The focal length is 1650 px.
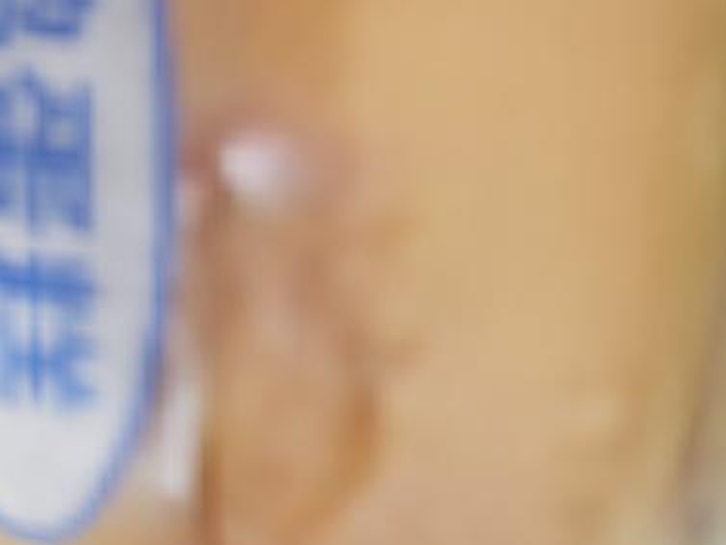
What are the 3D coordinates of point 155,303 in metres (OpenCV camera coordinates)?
(-0.014, 0.002, 0.114)

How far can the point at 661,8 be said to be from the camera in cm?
10.6

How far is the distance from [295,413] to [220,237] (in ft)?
0.043

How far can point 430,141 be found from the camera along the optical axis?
0.107 m

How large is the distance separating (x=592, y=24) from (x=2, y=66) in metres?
0.040

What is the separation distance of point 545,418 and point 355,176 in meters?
0.021

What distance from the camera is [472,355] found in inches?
4.37

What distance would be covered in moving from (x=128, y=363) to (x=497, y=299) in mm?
26

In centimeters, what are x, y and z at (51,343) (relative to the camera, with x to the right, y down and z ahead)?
(-2.2, 0.5, 11.7)

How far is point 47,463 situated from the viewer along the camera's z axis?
0.119 meters

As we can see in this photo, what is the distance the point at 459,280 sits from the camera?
0.110 metres

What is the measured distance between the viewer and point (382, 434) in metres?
0.113

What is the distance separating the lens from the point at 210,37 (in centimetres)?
10.8

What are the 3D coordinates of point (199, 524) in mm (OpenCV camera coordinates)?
(-12, 18, 118)

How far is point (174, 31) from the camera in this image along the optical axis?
0.357 ft

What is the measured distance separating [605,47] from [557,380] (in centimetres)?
2.3

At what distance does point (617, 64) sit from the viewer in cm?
10.7
